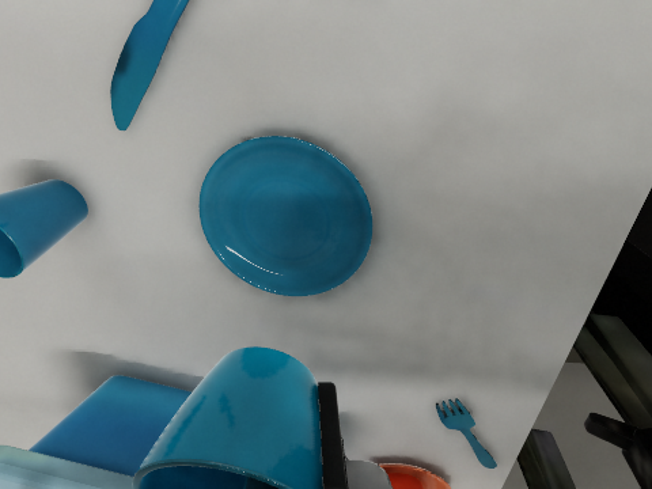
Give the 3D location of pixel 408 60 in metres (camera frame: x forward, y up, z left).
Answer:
(0.140, 0.080, -0.035)

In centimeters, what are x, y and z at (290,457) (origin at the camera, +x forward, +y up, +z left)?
(8.4, -5.6, 1.0)

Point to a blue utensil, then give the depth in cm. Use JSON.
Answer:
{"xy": [137, 64], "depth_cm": 14.7}

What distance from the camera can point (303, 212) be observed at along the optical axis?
17.9cm

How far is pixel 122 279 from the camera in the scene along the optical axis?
22.6cm

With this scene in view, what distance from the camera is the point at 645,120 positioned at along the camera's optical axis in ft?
0.476

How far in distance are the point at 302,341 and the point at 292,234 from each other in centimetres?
9.6

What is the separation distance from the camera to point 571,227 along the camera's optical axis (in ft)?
0.570

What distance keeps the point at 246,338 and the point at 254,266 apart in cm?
7.6

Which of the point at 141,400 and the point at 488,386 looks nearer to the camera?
the point at 488,386

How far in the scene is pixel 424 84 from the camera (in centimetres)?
14.5

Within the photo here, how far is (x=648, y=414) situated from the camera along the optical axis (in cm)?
22.5

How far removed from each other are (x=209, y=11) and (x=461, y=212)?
6.05 inches

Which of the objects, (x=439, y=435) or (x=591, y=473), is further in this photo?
(x=591, y=473)

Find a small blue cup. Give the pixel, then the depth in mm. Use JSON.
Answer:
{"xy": [33, 226], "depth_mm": 156}

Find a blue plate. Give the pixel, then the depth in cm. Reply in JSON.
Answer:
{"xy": [295, 209], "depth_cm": 17.9}

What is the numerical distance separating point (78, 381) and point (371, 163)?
35.5 cm

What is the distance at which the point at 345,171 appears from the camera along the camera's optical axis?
158 millimetres

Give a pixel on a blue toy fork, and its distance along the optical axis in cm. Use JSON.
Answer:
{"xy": [459, 419], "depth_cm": 25.9}

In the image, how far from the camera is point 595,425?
8.51 inches

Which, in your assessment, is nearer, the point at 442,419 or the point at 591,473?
the point at 442,419
